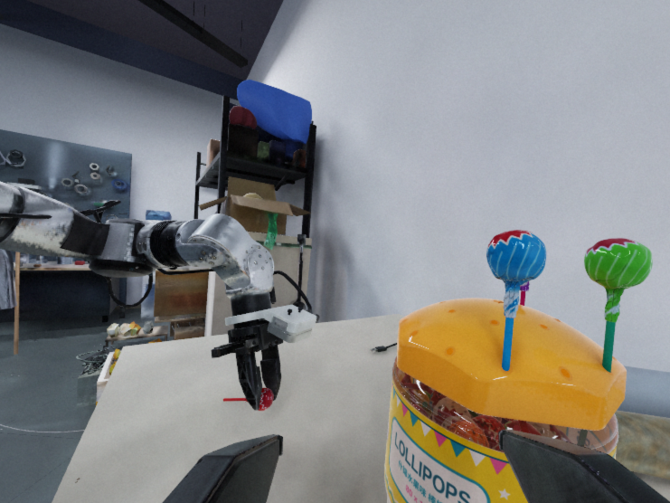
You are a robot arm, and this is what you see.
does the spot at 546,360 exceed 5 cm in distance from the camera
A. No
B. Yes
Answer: B
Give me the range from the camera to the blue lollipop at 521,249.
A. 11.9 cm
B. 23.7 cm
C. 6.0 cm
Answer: A
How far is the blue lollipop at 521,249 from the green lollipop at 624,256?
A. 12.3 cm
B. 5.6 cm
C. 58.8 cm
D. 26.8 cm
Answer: B
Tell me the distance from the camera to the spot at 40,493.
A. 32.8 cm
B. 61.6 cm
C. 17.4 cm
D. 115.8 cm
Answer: D
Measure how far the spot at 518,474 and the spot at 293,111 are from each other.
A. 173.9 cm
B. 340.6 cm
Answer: A
